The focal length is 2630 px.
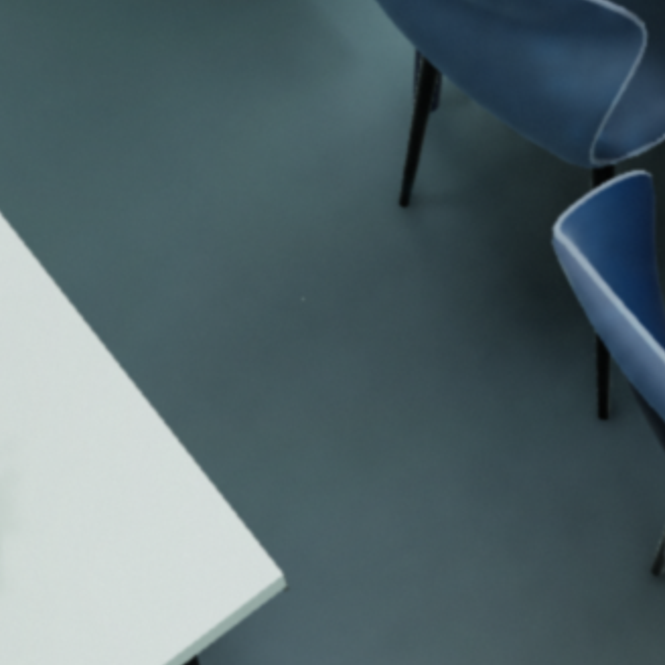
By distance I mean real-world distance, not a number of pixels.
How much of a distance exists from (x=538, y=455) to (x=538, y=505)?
2.49 inches

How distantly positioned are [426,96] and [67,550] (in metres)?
1.010

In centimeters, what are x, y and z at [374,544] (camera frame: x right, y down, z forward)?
(4.5, 22.8, 282.6)

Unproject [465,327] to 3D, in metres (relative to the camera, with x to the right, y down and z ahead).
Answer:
(0.150, -0.006, 2.962)

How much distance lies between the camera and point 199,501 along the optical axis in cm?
202.8

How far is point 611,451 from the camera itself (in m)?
2.845

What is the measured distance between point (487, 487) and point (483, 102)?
1.701 ft

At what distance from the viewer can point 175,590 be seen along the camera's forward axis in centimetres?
198.7

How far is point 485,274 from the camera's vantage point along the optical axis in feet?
9.834

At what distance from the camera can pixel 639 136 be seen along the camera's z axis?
254.0 centimetres

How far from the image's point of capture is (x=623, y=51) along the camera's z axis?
2.355 m

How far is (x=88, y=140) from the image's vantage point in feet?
10.468

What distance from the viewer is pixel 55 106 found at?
322.8 centimetres

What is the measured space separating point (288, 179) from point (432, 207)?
7.09 inches

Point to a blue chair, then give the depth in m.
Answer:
(639, 47), 2.352 m
